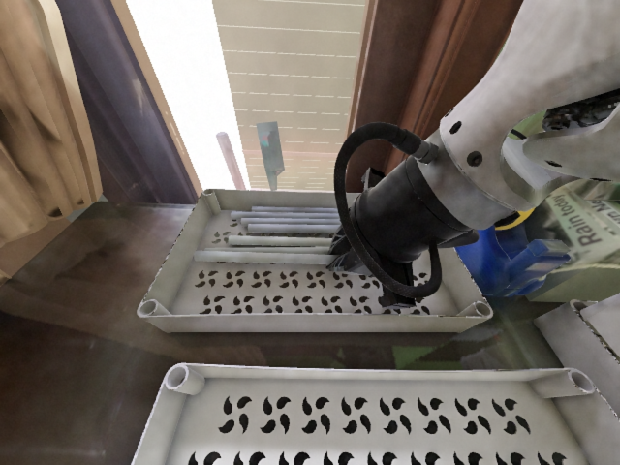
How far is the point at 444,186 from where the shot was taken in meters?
0.125

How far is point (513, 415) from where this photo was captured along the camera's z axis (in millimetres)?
191

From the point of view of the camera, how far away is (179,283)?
0.867ft

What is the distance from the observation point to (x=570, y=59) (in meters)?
0.074

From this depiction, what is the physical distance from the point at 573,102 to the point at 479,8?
23.0 centimetres

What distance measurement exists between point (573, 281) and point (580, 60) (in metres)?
0.294

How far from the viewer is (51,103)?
0.214 m

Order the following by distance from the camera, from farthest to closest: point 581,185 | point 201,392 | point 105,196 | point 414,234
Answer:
point 105,196, point 581,185, point 201,392, point 414,234

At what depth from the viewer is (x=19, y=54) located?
180mm

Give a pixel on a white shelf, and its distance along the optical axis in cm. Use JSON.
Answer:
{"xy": [189, 418], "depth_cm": 18.2}

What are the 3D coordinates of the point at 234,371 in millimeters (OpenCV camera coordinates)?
(-65, 120, 182)

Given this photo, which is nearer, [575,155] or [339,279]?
[575,155]

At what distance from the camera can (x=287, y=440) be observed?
0.574ft

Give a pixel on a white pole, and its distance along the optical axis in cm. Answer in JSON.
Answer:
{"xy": [286, 260], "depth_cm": 26.5}

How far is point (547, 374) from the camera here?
7.54 inches

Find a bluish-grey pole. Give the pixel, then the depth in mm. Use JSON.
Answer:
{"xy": [318, 211], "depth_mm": 352}

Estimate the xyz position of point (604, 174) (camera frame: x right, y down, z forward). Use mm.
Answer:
(126, -25, 89)

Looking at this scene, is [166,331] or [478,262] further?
[478,262]

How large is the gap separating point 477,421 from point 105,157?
0.587 meters

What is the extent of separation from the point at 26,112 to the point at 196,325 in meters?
0.276
